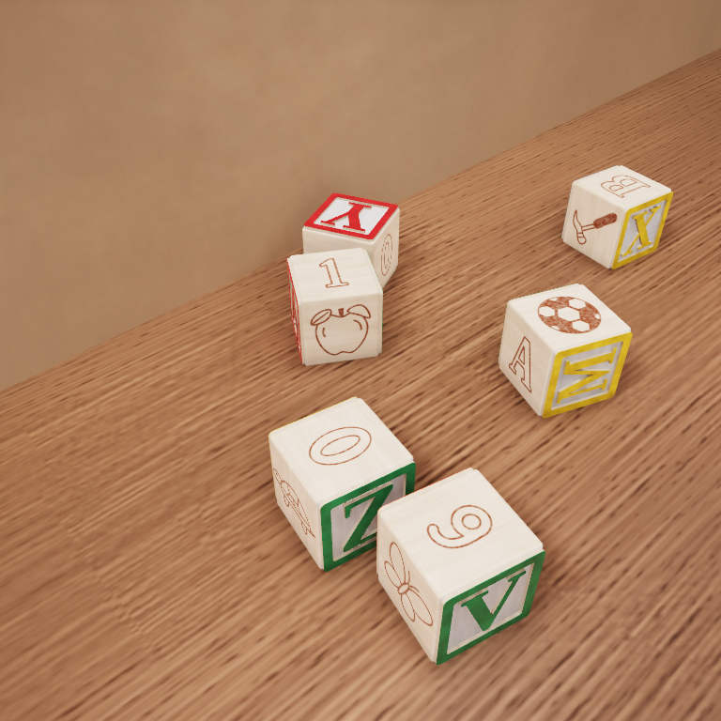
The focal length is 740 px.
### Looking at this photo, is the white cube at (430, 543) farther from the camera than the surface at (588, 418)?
no

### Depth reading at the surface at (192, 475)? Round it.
23 cm

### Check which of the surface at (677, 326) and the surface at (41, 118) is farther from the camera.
the surface at (677, 326)

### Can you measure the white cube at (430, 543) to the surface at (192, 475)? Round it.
9 cm

